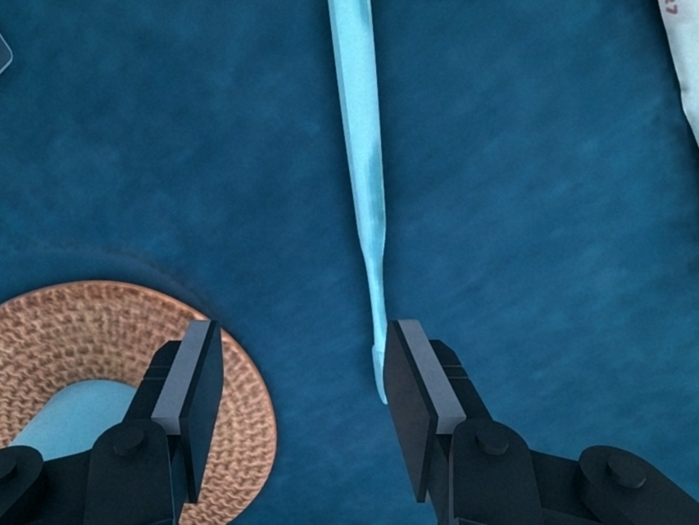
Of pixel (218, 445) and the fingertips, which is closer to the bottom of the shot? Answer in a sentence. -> Pixel (218, 445) is nearer the bottom of the shot than the fingertips.
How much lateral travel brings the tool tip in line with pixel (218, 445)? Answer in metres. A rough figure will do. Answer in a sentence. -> The horizontal offset in the image from the tool tip to pixel (218, 445) is 0.04 m left.
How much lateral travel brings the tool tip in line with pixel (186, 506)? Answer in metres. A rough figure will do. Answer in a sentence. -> The horizontal offset in the image from the tool tip to pixel (186, 506) is 0.06 m left.
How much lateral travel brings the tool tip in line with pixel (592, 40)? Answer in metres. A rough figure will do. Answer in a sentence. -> The horizontal offset in the image from the tool tip to pixel (592, 40) is 0.10 m right.
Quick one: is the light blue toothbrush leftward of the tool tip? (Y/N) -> N
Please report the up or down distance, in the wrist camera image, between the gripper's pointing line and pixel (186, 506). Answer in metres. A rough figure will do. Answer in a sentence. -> The up/down offset of pixel (186, 506) from the tool axis, in the tool frame, is 0.14 m down.
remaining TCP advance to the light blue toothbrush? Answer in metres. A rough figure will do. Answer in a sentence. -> The forward distance from the fingertips along the gripper's axis to the light blue toothbrush is 0.07 m.
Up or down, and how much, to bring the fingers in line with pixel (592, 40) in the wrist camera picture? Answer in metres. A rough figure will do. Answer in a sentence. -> In the end effector frame, the vertical misalignment between the approach axis and pixel (592, 40) is 0.07 m up.
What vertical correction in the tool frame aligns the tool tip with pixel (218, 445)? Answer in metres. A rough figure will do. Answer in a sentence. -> In the wrist view, the vertical jog that puts the tool tip in line with pixel (218, 445) is 0.10 m down.
